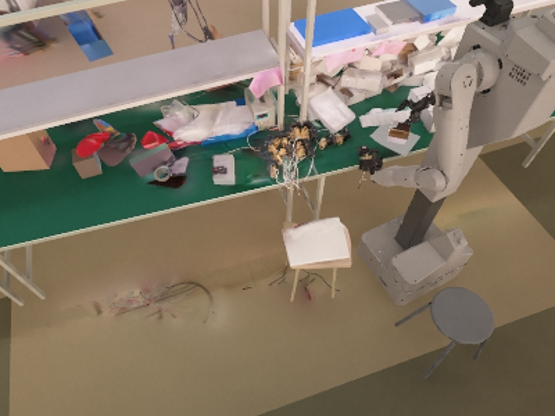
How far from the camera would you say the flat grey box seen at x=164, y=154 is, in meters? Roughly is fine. Roughly 2.3 m.
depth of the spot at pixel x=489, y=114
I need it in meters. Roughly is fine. Roughly 1.7 m.
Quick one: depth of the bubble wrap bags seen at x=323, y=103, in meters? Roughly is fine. Roughly 2.6 m.
